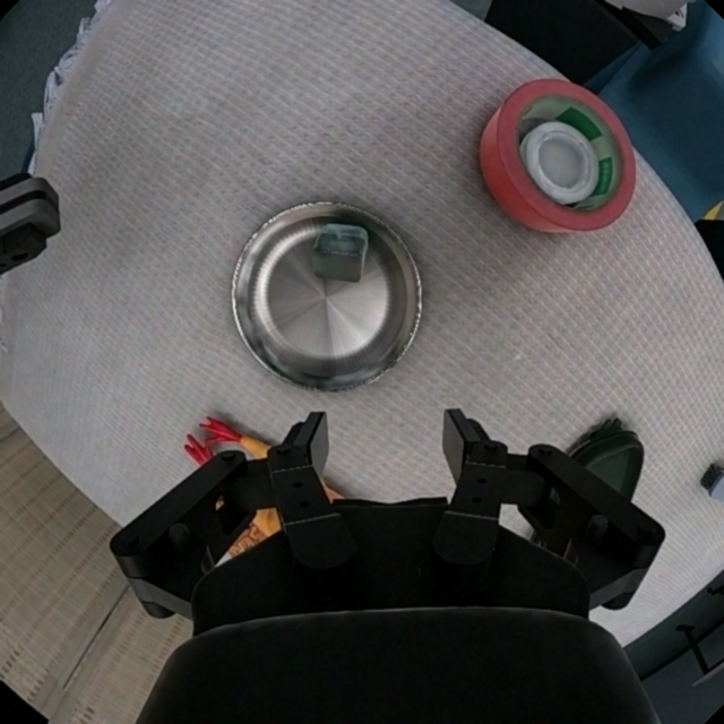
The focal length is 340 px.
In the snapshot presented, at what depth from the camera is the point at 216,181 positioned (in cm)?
22.3

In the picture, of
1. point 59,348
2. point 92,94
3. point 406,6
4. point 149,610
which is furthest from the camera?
point 59,348

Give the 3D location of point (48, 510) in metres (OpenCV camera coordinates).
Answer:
(-0.651, 0.309, 0.451)

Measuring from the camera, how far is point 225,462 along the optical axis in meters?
0.104

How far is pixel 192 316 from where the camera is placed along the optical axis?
10.31 inches

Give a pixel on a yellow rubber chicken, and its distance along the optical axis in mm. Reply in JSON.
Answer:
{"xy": [205, 453], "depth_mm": 277}

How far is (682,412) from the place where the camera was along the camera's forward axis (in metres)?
0.243

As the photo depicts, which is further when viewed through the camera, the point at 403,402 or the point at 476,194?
the point at 403,402

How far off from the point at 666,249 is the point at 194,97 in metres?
0.413

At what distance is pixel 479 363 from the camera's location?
0.823 feet

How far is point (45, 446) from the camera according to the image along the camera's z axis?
1.157ft

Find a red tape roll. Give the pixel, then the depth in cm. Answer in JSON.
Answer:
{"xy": [611, 192], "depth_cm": 16.1}

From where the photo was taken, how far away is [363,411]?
0.898 ft

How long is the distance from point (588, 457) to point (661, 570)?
0.396m

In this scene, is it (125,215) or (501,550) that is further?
(125,215)

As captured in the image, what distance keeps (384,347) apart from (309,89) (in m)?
0.204

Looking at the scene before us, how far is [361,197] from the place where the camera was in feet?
0.721

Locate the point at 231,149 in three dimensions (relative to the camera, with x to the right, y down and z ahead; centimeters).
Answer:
(-9.9, -16.1, 21.4)

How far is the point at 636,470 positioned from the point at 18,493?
1.021 m
